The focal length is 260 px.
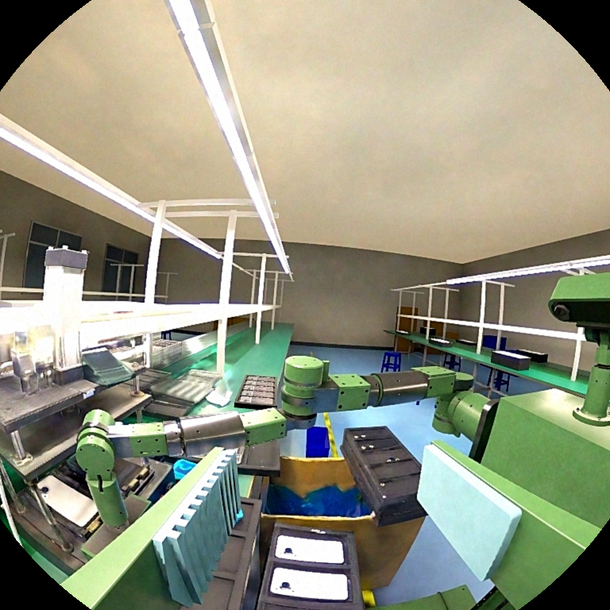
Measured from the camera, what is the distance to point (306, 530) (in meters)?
0.48

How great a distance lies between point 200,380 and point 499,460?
137.9cm

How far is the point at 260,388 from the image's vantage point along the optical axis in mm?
1371

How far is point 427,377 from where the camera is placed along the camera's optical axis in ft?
1.50

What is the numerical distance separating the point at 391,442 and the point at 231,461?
1.07m

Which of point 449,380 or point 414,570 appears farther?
point 414,570

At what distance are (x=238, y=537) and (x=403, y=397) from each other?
456mm

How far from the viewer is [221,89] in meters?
0.42

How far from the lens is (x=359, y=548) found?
61.3 cm

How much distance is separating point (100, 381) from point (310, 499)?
1.10 m

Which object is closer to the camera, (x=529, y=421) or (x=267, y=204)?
(x=529, y=421)

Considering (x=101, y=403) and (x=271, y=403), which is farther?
(x=271, y=403)

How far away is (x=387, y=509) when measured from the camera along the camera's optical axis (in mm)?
567

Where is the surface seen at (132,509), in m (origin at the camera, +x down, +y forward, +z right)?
(0.317, 0.242, -0.268)

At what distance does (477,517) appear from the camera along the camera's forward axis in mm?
35

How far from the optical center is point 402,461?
77.2 centimetres

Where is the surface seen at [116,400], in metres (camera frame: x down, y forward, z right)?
(0.195, 0.399, -0.385)
